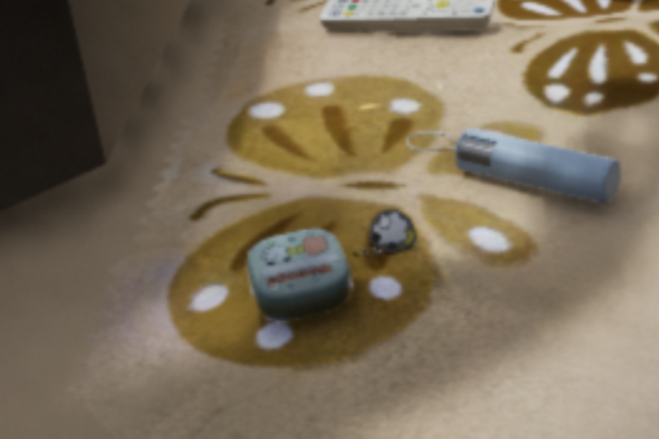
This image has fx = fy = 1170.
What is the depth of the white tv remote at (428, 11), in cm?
102.1
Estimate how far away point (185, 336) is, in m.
0.69
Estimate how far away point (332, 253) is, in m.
0.70
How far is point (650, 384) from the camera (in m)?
0.61
